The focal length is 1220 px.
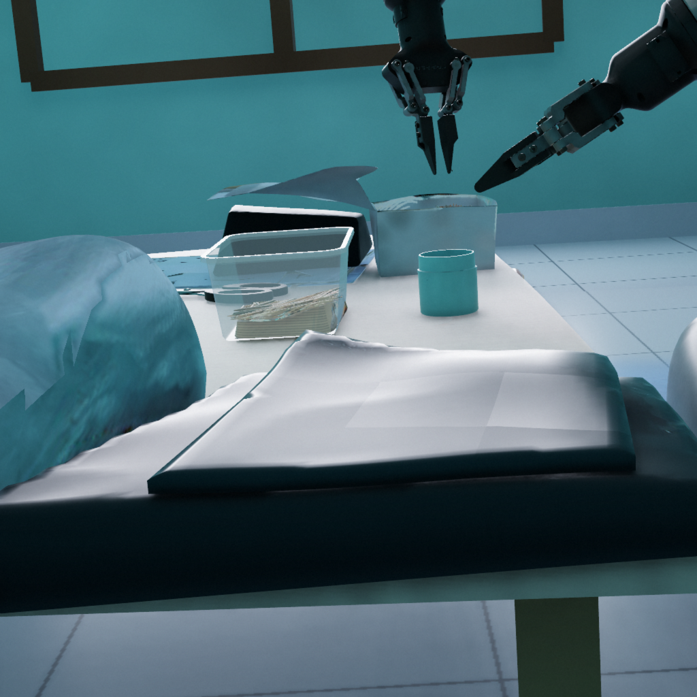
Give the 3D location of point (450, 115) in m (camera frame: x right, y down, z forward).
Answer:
(0.107, -0.243, 1.276)

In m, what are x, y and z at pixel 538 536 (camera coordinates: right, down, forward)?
(0.078, 0.077, 0.505)

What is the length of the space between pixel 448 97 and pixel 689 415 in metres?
0.45

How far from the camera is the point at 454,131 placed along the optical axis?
1276 mm

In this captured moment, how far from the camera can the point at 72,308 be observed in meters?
0.64

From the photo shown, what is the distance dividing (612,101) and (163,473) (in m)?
0.49

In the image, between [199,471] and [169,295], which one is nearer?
[199,471]

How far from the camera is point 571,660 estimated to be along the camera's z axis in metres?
0.60

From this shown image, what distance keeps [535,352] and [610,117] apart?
0.26m

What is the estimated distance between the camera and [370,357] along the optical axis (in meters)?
0.72

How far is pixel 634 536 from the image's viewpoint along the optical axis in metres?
0.50

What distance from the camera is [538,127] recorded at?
0.87 metres

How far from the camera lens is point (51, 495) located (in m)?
0.53

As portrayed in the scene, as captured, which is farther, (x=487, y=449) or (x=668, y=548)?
(x=487, y=449)

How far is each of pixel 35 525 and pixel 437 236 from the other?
0.84m

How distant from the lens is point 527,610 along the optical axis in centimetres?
59.4

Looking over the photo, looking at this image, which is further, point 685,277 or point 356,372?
point 685,277
